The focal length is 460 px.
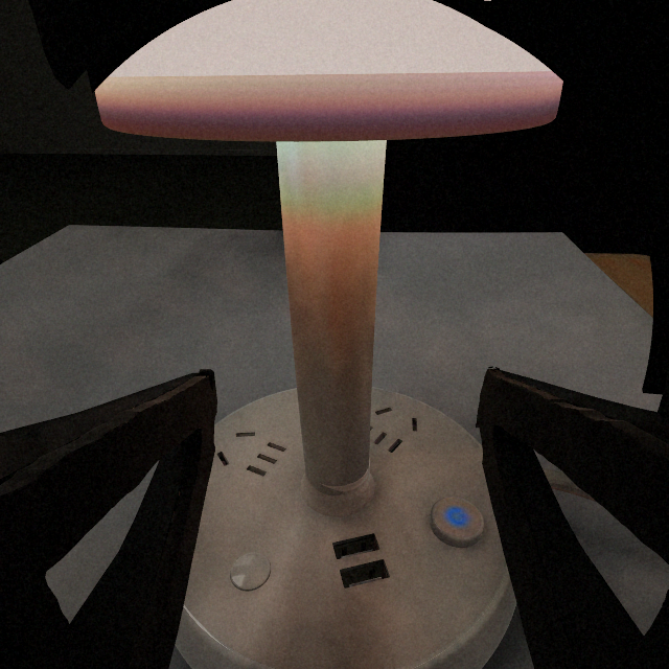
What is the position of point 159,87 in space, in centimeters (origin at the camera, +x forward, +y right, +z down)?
(6.1, -2.3, -3.3)

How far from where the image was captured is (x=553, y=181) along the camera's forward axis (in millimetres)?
1289

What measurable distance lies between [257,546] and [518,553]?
7.9 centimetres

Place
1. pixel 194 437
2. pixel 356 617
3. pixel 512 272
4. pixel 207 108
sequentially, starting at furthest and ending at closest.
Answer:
pixel 512 272 > pixel 356 617 > pixel 194 437 > pixel 207 108

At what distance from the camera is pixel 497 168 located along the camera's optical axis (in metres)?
1.296

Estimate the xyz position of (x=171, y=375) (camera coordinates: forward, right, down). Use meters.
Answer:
(0.256, -0.091, 0.023)

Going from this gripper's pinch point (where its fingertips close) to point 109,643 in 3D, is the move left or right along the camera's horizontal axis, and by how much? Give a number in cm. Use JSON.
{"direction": "left", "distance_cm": 3.7}

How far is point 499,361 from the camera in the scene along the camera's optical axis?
26.8 cm

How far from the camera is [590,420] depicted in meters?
0.059

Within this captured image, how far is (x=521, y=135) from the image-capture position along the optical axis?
1.257 m

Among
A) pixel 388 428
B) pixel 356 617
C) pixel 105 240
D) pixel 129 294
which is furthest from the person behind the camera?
pixel 105 240

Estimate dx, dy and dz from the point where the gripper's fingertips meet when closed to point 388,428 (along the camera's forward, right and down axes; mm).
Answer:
(72, 18, 22)

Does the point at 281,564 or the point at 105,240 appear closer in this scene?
the point at 281,564

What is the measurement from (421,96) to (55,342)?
0.294 m

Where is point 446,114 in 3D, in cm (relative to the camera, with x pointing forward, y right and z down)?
(6.0, 1.5, -2.9)

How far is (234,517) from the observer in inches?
5.60

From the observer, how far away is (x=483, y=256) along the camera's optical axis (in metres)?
0.407

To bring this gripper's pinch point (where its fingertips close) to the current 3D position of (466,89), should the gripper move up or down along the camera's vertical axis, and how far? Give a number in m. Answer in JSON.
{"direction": "up", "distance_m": 0.045}

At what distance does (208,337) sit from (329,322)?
19.9 centimetres

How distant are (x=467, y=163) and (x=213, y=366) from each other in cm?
125.3

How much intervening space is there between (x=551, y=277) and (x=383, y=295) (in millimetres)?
140

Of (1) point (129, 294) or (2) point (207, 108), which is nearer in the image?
(2) point (207, 108)

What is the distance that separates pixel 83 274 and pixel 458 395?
0.310m

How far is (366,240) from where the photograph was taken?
0.102 m

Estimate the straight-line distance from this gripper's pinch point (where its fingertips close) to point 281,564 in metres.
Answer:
0.059

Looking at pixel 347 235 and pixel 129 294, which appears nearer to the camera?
pixel 347 235

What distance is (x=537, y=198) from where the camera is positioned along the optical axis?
1.304 m
